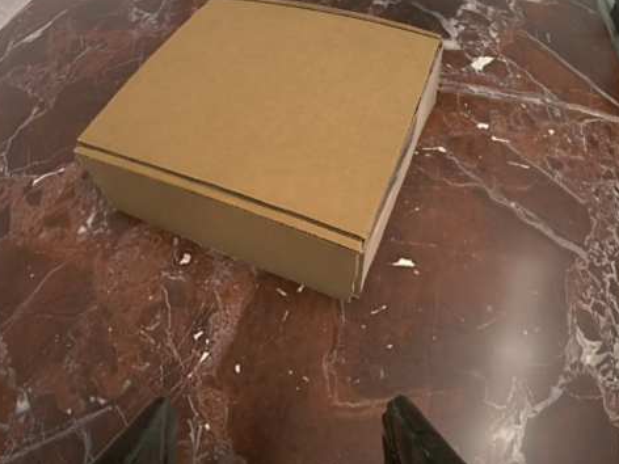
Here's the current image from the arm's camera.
Input: how far away is the brown cardboard box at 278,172 from the camera in this shot
Output: About 165 mm.
Input: How far does the camera sit from the spot at 57,342?
Output: About 197 mm.
Input: sideways offset the spot at 57,342 vs gripper
Output: 120 mm to the left.
